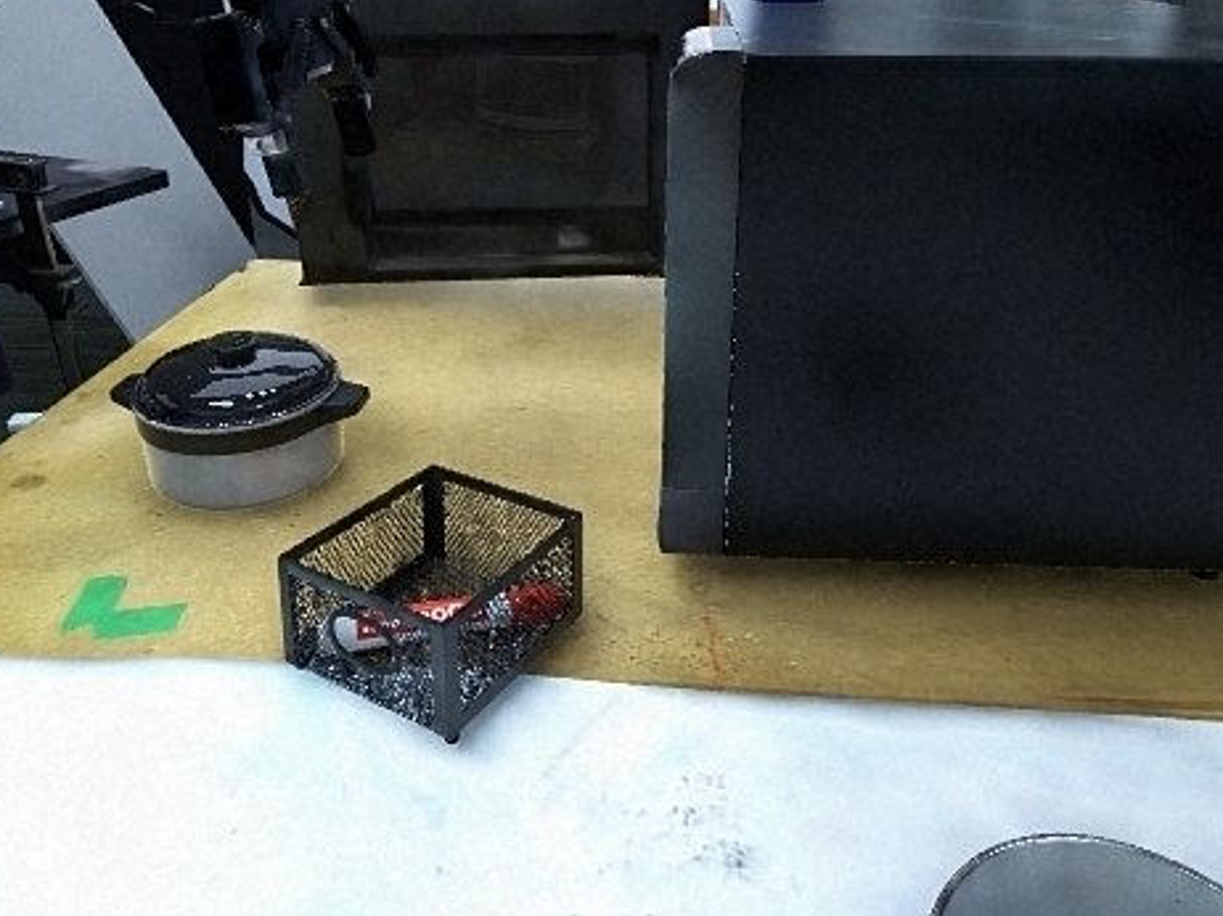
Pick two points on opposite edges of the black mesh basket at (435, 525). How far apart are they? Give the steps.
Real size ~ 12.5 cm
Edges: (320, 531), (550, 644)
Size in the image = sqrt((550 - 320)**2 + (644 - 531)**2) = 256 px
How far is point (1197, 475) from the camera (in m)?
0.503
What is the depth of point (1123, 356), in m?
0.482
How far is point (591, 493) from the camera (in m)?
0.638
